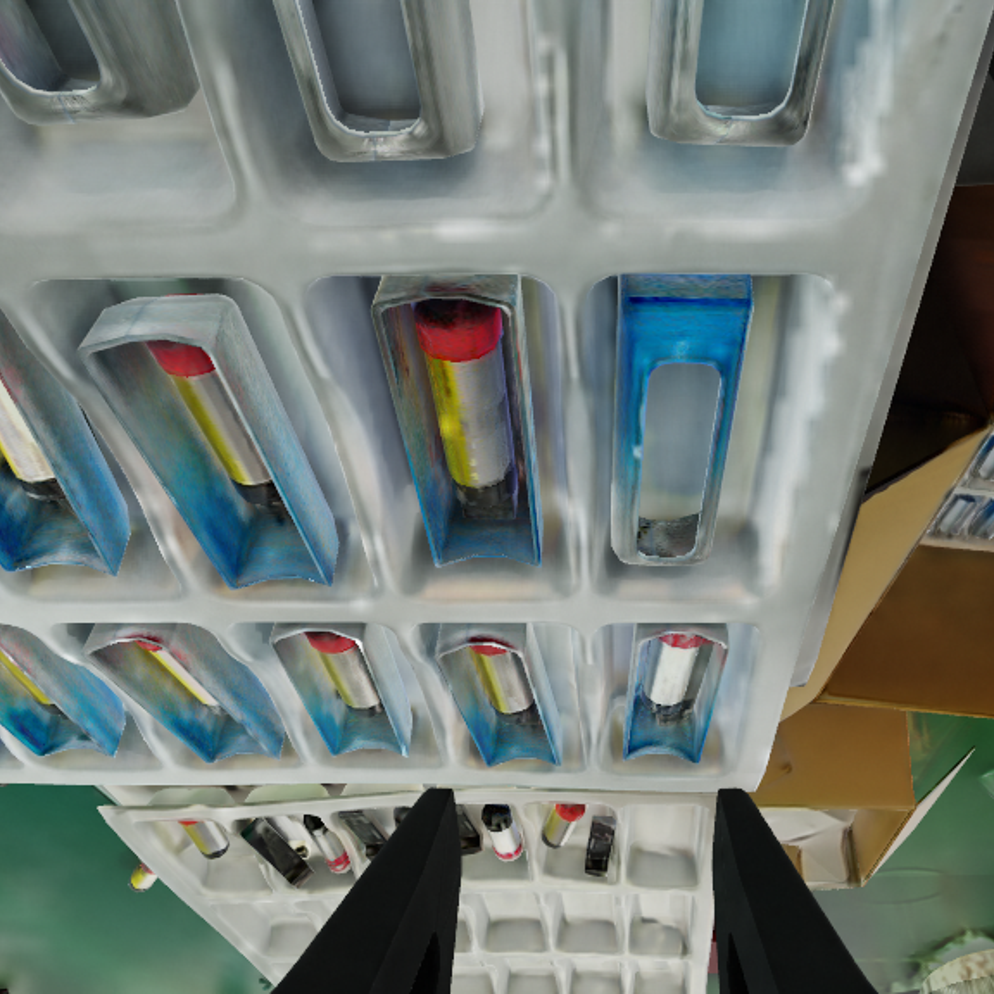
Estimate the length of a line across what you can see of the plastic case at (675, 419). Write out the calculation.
True size ≈ 2.5 cm
Opposite edges: (614, 417), (733, 421)
Size in the image = √((733 − 614)² + (421 − 417)²) = 119 px
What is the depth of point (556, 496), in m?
0.232
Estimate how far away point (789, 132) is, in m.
0.137
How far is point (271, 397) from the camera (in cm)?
19.4
